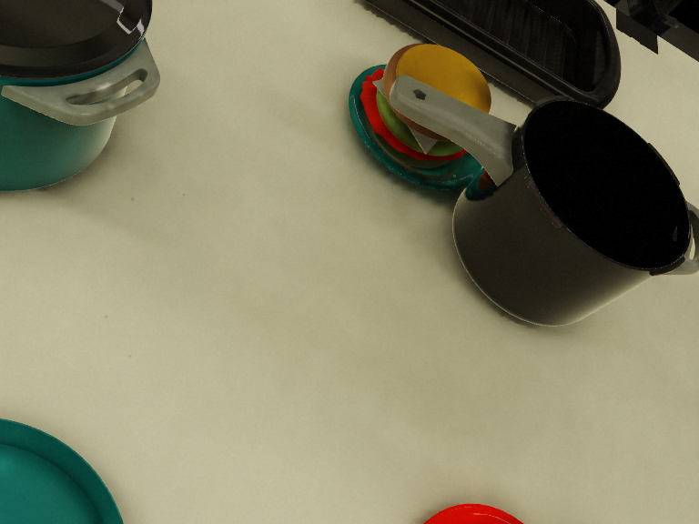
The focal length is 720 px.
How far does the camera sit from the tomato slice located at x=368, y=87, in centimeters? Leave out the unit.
44.4
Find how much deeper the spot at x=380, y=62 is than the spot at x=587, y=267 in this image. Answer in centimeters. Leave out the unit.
12.6
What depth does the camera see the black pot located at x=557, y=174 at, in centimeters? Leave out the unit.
46.6
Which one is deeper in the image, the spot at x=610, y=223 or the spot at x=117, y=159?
spot at x=610, y=223
